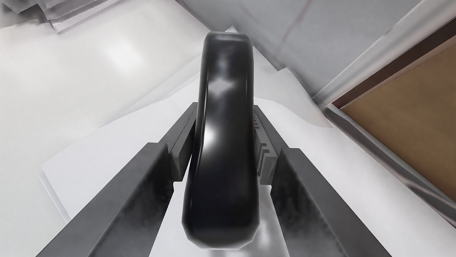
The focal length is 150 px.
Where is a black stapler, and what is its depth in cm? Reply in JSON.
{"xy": [224, 124], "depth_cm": 5.8}
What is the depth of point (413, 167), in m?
0.162
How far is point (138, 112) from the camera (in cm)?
13.4
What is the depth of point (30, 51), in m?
0.189
